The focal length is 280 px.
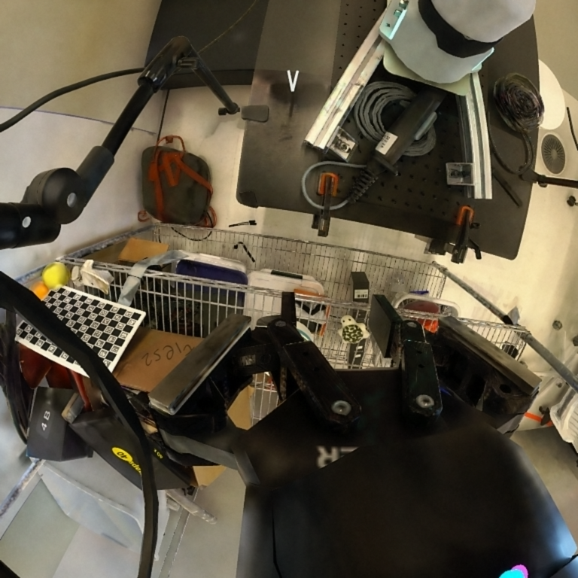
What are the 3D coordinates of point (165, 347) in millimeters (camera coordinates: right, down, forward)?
(-277, 130, 583)

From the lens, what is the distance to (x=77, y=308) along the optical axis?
53.4 cm

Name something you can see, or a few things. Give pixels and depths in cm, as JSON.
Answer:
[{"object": "pale plastic strip", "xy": [124, 298], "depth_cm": 61.2}, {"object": "toy turtle", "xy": [348, 328], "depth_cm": 57.5}, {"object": "rucksack", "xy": [179, 203], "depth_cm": 112.5}, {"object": "yellow ball", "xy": [52, 276], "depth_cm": 52.9}, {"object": "translucent strip", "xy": [161, 259], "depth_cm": 69.5}]

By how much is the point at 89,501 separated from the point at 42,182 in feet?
4.288

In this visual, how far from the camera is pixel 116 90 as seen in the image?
28.84 inches

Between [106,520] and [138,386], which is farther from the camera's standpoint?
[106,520]

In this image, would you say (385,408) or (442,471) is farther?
(385,408)

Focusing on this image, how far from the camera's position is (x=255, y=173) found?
47.0 centimetres

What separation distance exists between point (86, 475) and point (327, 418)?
0.953m

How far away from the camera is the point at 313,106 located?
42.0 cm

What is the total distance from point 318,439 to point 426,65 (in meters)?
0.480

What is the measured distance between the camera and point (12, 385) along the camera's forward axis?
38.5cm

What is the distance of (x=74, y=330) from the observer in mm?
489

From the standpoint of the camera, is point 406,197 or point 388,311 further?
point 406,197

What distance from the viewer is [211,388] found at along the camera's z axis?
82mm

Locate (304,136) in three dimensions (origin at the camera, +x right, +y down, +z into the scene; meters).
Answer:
(0.027, -0.264, 0.441)

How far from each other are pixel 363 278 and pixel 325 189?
68.7 cm

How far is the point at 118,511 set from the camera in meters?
0.742
